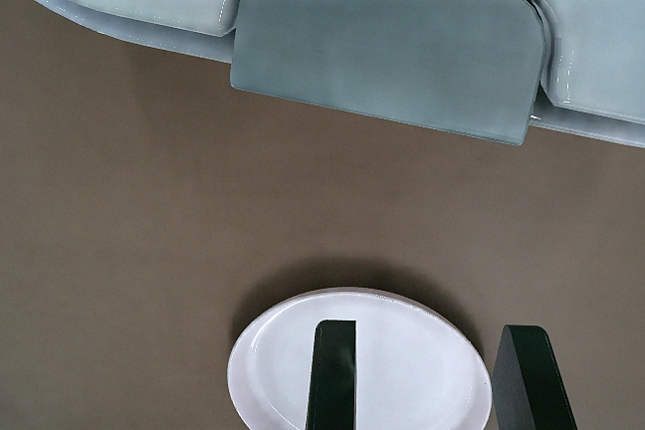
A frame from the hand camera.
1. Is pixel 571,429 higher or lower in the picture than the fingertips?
Lower.
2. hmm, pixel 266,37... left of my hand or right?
Left.
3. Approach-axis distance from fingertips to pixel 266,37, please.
Approximately 4.1 cm.
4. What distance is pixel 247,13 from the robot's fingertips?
Approximately 7.9 cm.
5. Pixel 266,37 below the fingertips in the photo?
No.
